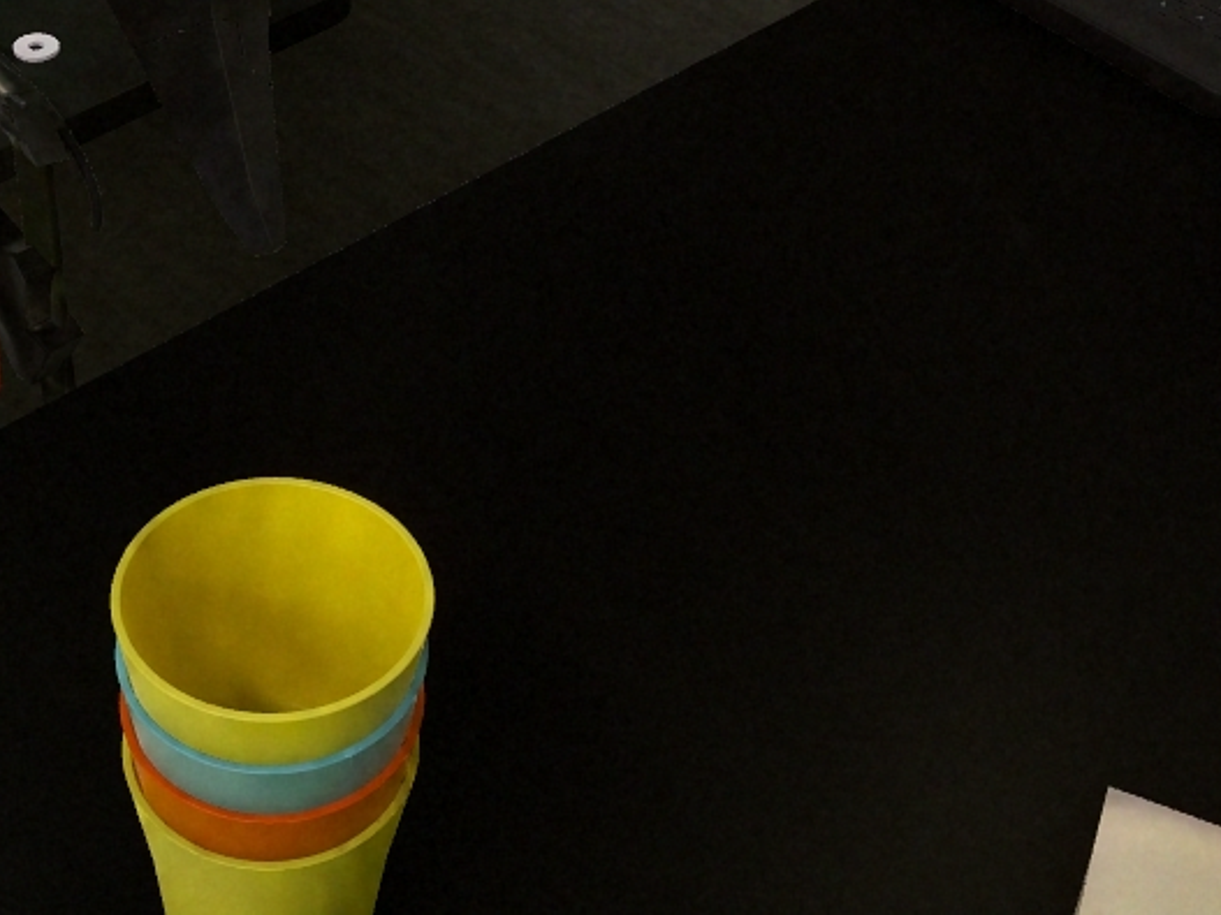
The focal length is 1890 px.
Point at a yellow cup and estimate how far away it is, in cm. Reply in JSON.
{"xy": [237, 628], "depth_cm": 51.8}
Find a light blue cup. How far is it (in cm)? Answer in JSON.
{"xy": [221, 779], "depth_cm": 45.4}
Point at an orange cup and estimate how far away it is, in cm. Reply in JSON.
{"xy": [318, 832], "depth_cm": 46.9}
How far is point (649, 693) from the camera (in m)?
0.622
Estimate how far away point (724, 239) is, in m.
0.815
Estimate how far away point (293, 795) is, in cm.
45.8
